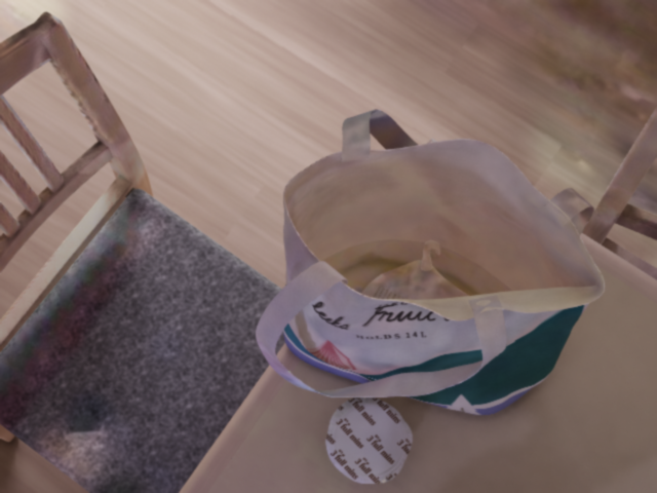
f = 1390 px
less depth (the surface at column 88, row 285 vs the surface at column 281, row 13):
the surface at column 88, row 285
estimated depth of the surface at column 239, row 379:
2.0m
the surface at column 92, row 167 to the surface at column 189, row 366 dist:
0.3m
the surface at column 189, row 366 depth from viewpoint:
2.0m
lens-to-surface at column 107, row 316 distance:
2.0m
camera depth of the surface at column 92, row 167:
2.0m
